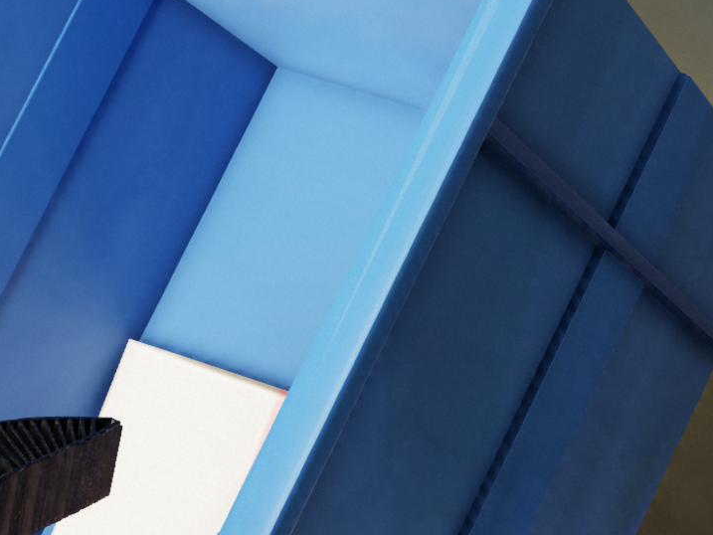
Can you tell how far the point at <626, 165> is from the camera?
355 millimetres
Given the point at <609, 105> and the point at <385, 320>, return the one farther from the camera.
the point at <609, 105>
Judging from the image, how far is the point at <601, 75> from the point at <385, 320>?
91 millimetres
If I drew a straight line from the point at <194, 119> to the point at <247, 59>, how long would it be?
35 millimetres
